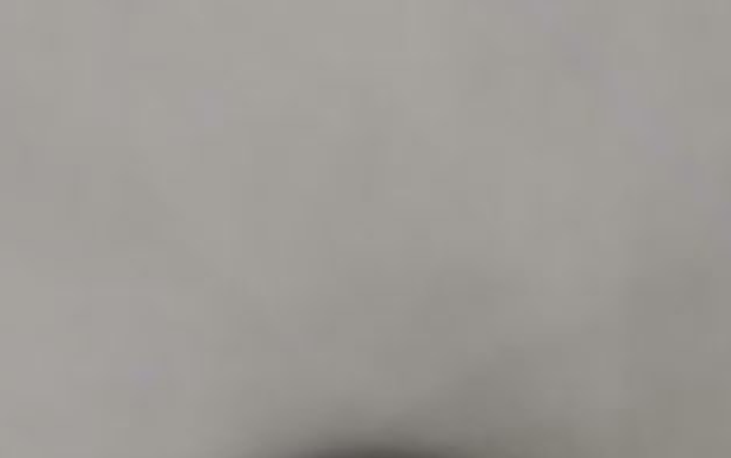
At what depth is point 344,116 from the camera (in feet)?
0.825

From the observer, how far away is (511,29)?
250 mm

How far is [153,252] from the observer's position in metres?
0.253

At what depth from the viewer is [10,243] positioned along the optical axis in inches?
9.97

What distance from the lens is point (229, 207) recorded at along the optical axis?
253 millimetres

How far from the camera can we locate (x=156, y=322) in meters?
0.255

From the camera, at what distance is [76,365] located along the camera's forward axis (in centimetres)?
25.5

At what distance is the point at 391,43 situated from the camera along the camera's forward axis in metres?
0.250

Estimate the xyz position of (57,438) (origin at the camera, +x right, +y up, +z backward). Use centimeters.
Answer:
(-5.6, -3.8, -25.7)

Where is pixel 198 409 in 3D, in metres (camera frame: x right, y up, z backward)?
(-0.030, -0.033, -0.256)

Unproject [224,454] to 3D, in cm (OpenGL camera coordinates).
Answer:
(-2.6, -4.1, -25.7)

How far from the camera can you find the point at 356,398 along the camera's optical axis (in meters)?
0.256

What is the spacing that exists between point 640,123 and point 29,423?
122 mm
